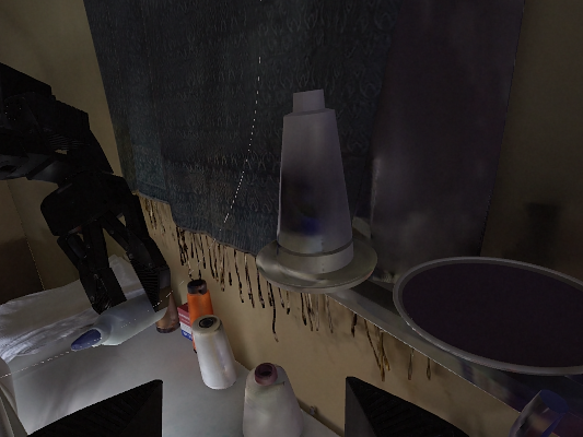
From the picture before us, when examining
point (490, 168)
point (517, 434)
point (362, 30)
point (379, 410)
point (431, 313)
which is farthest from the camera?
point (362, 30)

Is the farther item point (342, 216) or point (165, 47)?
point (165, 47)

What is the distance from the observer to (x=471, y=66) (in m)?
0.248

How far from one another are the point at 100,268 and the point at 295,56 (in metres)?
0.310

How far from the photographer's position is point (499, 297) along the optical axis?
22.9 cm

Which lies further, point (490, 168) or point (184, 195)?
point (184, 195)

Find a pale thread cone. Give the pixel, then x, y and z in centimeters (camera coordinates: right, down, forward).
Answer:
(311,131), at (1.3, -6.0, 25.9)

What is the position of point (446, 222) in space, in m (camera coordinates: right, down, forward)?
(0.117, 0.003, 0.290)

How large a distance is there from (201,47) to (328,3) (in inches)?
7.13

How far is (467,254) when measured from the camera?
287mm

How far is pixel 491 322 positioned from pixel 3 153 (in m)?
0.385

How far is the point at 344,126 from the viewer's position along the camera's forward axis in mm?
317

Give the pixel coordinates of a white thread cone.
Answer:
(213, 349)

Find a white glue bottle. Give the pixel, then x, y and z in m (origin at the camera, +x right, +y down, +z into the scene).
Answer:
(138,309), at (-0.156, 0.093, 0.372)

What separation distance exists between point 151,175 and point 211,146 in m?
0.192

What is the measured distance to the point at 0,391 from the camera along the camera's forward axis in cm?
28.6

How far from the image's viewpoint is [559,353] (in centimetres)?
18.2

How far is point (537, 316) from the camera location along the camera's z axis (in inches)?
8.26

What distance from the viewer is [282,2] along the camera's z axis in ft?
1.063

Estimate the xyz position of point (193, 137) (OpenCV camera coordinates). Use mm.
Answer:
(-129, -107, 484)
